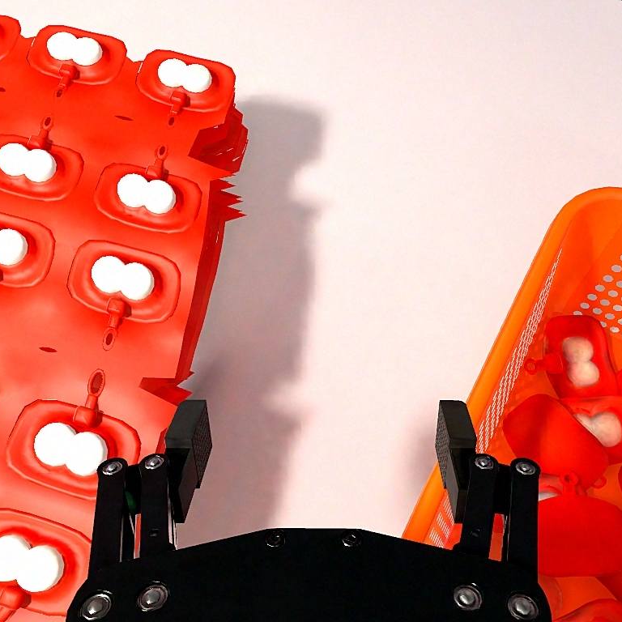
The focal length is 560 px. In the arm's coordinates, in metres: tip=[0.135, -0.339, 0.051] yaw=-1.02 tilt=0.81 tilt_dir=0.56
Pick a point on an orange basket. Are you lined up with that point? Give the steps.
Orange basket: pixel (611, 208)
Going straight down, the gripper lands at: (333, 461)
Error right in the picture: about 0.131 m
Error up in the picture: about 0.108 m
Picture right, in the arm's axes = (cos(yaw), sin(yaw)) = (cos(-1.02), sin(-1.02)) = (0.523, -0.852)
Picture up, in the arm's axes = (-sin(yaw), cos(yaw)) = (0.852, 0.523)
Move = error right * picture right + error up * picture up = 0.131 * (0.523, -0.852) + 0.108 * (0.852, 0.523) = (0.161, -0.055) m
New position = tip + move = (0.135, -0.339) + (0.161, -0.055) = (0.296, -0.394) m
Distance to move = sqrt(0.161^2 + (-0.055)^2) = 0.170 m
Lined up (within 0.02 m)? 0.170 >= 0.02, so no
